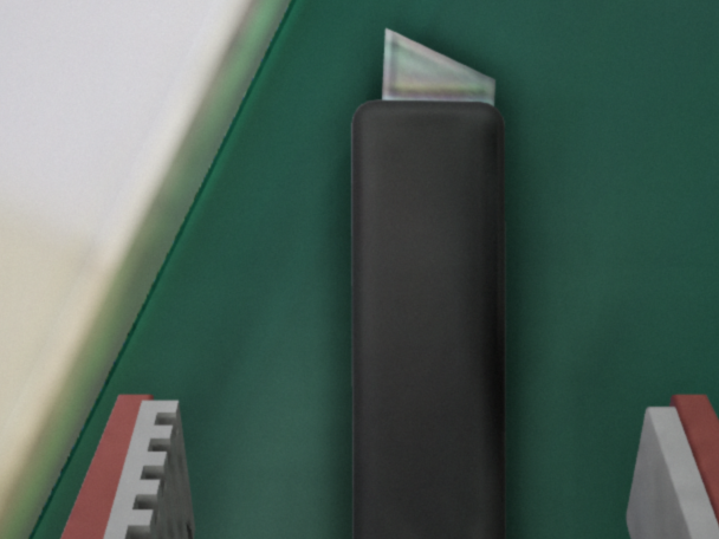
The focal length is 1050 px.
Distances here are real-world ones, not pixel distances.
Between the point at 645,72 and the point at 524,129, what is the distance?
0.85 inches

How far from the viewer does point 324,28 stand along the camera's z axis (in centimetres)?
17.0

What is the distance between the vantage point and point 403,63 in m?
0.163

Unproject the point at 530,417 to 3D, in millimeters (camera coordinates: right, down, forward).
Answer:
(27, 24, 168)

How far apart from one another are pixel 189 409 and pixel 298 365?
0.019 metres

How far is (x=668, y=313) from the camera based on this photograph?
0.168 metres

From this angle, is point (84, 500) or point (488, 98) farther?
point (488, 98)

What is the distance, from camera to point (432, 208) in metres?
0.155

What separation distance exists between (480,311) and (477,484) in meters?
0.026

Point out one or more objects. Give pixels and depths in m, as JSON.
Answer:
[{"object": "black utility knife", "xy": [447, 205], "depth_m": 0.155}]

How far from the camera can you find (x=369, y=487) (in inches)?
6.15

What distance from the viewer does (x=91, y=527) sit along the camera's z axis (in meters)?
0.100

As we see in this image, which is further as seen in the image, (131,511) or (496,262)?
(496,262)

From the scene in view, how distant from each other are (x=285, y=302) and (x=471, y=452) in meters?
0.038

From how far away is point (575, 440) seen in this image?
0.550 feet

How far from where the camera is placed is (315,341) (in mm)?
169

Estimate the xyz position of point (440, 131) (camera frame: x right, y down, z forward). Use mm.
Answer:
(12, -20, 155)

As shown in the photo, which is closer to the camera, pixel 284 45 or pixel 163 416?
pixel 163 416
